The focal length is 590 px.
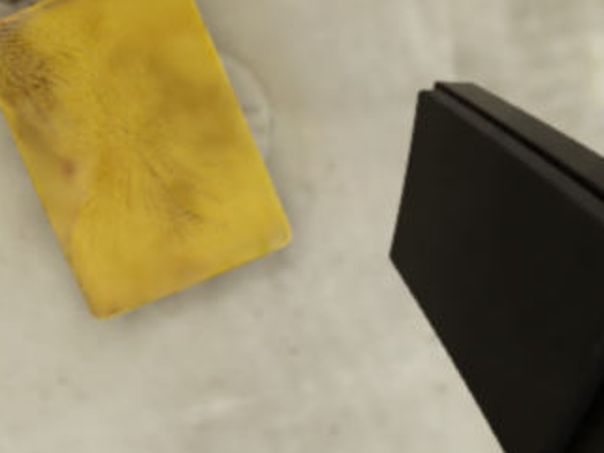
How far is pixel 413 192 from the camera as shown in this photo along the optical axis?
8.4 cm

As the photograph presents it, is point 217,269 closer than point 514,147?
No

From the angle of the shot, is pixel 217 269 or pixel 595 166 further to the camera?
pixel 217 269

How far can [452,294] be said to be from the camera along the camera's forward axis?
73 mm

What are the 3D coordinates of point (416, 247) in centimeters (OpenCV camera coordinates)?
(1.6, 0.3, 8.3)

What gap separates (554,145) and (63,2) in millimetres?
159

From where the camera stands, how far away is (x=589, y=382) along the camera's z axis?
0.160ft

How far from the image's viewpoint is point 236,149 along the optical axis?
18.8 cm

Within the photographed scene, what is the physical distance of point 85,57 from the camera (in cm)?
17.1

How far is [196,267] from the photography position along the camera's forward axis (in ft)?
0.63

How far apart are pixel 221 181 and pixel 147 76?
0.135ft

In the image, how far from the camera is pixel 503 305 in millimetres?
61

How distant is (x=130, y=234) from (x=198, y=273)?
2.6 centimetres

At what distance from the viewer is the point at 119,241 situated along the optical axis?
7.27 inches

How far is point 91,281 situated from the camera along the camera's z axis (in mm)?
185

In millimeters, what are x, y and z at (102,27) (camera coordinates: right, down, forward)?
(-62, -62, 170)

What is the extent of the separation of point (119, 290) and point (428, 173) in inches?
5.33

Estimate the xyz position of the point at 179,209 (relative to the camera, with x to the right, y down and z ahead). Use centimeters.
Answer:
(-3.9, -0.5, 18.7)

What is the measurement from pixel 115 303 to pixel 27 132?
0.06 m

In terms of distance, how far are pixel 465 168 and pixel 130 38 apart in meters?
0.14
